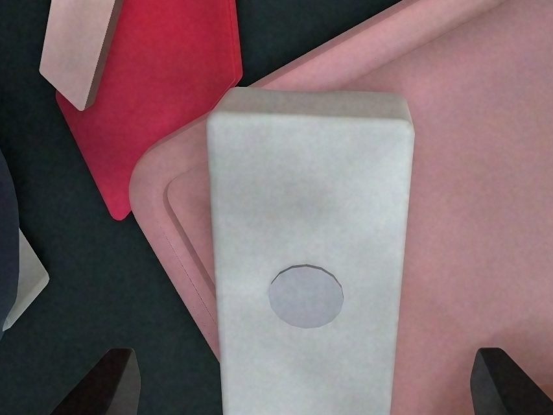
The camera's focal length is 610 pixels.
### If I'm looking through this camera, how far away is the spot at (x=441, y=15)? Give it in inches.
Approximately 4.7 in

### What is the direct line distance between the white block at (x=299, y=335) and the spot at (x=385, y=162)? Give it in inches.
Approximately 1.7 in

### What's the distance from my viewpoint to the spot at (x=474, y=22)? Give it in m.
Approximately 0.123 m

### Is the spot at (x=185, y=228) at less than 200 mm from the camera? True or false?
True

